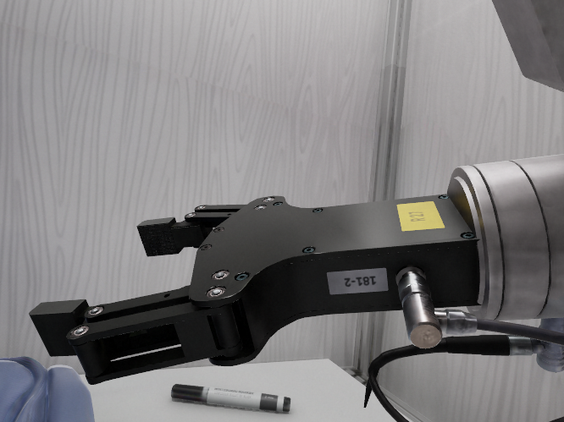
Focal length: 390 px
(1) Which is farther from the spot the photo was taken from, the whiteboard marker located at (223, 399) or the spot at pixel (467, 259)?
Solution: the whiteboard marker located at (223, 399)
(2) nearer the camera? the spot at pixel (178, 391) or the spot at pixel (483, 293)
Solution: the spot at pixel (483, 293)
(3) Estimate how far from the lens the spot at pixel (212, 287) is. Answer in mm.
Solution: ~122 millimetres
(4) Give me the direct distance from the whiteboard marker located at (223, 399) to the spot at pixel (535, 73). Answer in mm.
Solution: ~461 millimetres
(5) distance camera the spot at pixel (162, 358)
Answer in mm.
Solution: ~124 millimetres
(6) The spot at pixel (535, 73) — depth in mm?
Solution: ~119 millimetres
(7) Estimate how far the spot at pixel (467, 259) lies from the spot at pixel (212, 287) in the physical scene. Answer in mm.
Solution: ~81 millimetres
